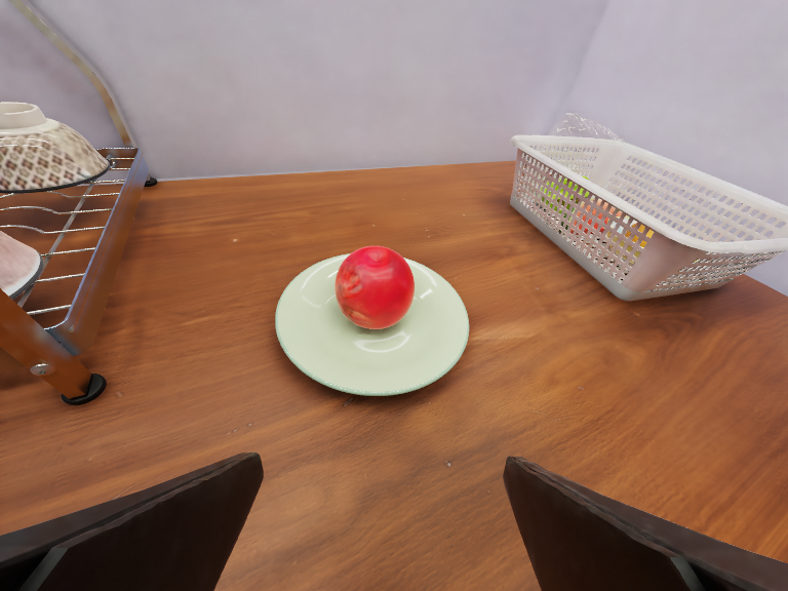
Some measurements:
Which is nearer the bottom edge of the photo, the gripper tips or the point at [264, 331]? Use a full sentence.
The gripper tips are closer to the bottom edge than the point at [264, 331].
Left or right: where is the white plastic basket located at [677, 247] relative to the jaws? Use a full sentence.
Relative to the gripper, the white plastic basket located at [677, 247] is on the right.
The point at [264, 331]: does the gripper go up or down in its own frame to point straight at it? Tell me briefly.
Move down.
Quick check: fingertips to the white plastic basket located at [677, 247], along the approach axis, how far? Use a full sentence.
Only counting the approach direction, the white plastic basket located at [677, 247] is forward of the fingertip plane by 22.4 cm.
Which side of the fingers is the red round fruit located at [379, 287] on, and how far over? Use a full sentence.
The left-right offset of the red round fruit located at [379, 287] with respect to the end effector is 0.7 cm left.
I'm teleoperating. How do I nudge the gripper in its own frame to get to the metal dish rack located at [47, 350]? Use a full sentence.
Move the gripper 21.7 cm left, 2.1 cm down and 8.7 cm forward.
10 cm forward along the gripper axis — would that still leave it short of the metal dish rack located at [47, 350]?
no
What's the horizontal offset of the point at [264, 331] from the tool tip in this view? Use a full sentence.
With respect to the gripper tips, the lateral displacement of the point at [264, 331] is 12.0 cm left.
